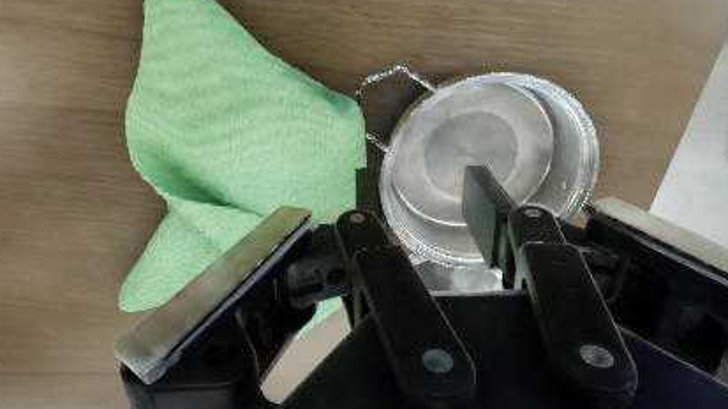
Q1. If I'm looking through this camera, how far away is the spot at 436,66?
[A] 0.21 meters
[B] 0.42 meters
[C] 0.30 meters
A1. A

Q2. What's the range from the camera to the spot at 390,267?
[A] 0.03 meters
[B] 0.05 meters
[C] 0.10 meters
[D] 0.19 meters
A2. C

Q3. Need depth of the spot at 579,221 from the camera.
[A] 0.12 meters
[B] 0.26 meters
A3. B

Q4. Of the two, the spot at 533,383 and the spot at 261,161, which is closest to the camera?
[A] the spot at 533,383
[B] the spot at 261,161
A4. A

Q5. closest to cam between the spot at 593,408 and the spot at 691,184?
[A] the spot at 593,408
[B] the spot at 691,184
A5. A

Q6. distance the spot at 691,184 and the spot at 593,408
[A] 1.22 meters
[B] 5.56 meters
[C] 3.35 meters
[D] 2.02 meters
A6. A

